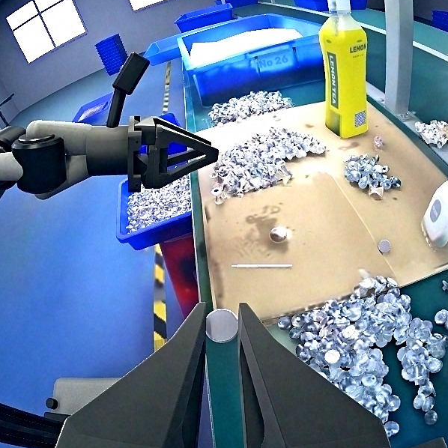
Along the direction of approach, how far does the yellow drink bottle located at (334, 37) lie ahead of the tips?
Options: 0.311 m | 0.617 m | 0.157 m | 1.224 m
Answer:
0.311 m
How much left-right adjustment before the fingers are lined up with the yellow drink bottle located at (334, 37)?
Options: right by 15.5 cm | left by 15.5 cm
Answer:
right by 15.5 cm
